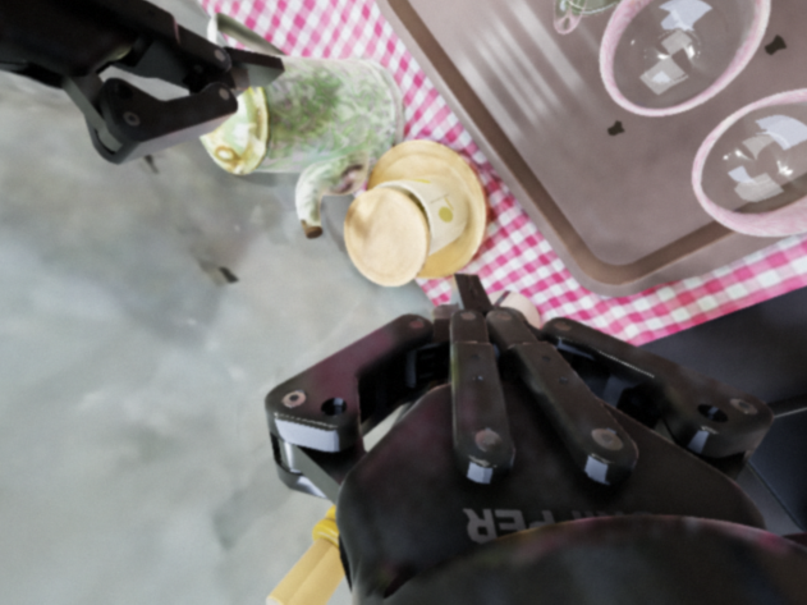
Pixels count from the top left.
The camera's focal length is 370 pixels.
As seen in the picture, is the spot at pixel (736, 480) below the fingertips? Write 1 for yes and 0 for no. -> 1.
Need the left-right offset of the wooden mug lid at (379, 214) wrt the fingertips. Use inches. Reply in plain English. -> The TCP must translate sideways to align with the wooden mug lid at (379, 214), by 2.0 inches left.
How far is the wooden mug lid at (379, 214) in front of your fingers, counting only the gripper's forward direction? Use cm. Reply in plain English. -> Counting only the direction the gripper points, the wooden mug lid at (379, 214) is ahead of the jaw tips by 19.9 centimetres.
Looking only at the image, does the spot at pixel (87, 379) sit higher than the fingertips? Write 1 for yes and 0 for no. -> 0.
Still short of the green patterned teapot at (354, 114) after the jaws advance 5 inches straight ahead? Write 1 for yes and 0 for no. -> 1
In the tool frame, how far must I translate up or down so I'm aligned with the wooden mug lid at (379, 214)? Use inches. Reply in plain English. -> In gripper coordinates, the vertical correction needed to align with the wooden mug lid at (379, 214) is 0.5 inches down.
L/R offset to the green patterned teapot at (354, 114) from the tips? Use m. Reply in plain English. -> Compared with the fingertips, the green patterned teapot at (354, 114) sits off to the side by 0.076 metres left.
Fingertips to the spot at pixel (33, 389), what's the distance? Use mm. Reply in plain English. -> Right now, the spot at pixel (33, 389) is 250 millimetres from the gripper tips.
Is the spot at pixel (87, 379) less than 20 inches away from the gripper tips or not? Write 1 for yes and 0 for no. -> 1
